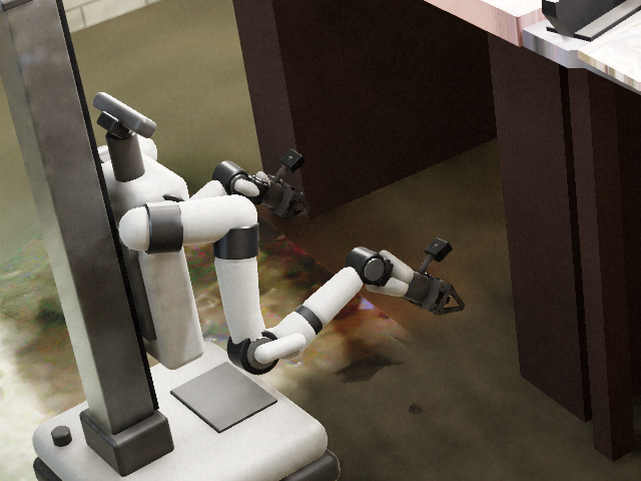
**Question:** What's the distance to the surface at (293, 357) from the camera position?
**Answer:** 326 cm

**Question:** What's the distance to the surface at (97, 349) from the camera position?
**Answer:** 327 cm

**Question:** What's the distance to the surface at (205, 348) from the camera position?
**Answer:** 374 cm

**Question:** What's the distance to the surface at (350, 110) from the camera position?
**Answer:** 448 cm

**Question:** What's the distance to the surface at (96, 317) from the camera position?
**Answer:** 324 cm

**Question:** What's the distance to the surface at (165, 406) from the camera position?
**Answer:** 358 cm

